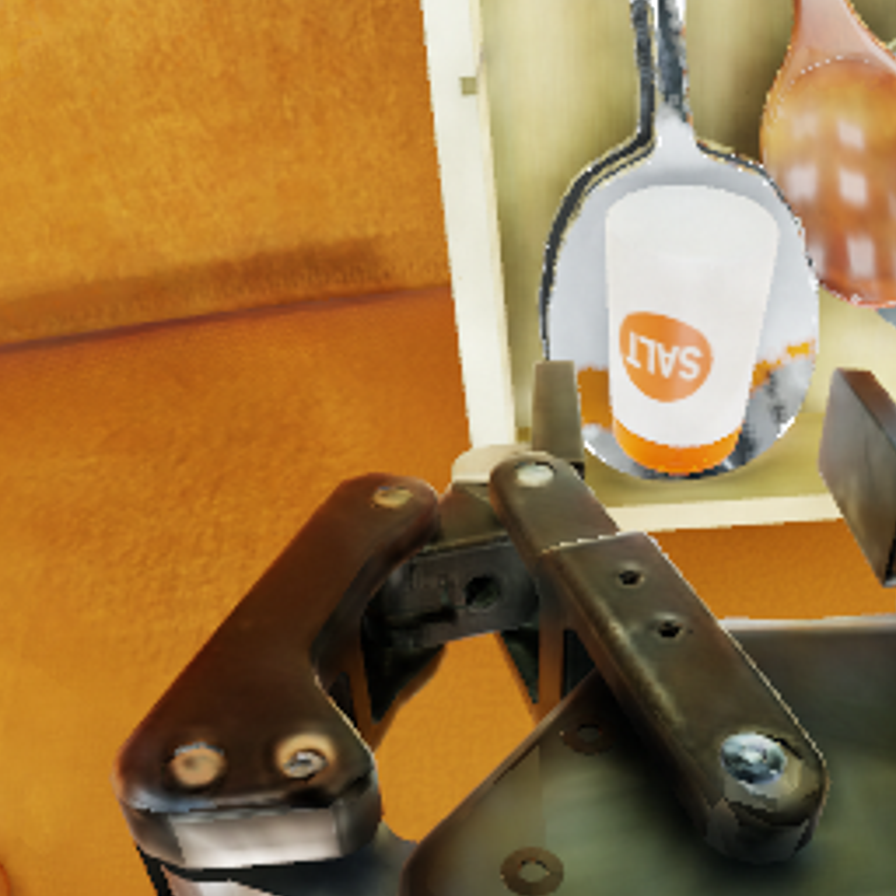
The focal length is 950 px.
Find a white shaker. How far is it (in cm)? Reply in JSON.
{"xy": [722, 260], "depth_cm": 16.4}
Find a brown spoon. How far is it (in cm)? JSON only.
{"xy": [845, 187], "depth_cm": 19.7}
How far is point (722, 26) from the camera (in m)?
0.18
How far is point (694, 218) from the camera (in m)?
0.18
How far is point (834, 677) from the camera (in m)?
0.09
